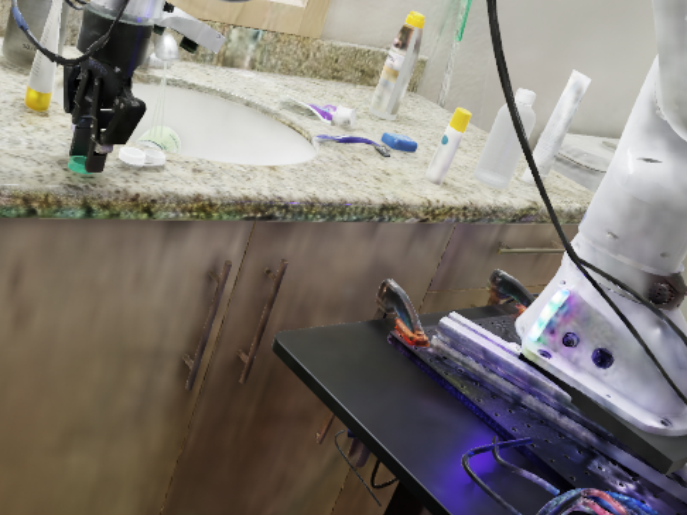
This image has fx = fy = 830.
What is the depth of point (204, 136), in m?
1.46
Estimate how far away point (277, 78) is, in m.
1.61
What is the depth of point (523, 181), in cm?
141.9
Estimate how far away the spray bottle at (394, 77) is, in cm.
146.1
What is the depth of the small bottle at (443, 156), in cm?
123.8
